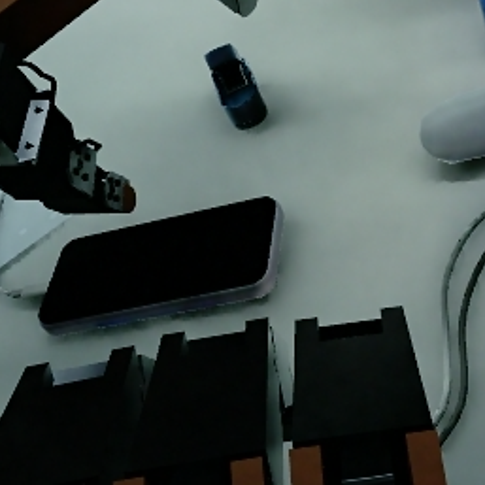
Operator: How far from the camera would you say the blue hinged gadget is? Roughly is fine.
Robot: The depth is 66 centimetres.
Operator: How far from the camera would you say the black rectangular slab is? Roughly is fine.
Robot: The depth is 55 centimetres.
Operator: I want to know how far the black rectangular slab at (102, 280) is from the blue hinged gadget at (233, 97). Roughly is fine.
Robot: About 18 centimetres apart.
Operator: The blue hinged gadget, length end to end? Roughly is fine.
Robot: My estimate is 6 centimetres.
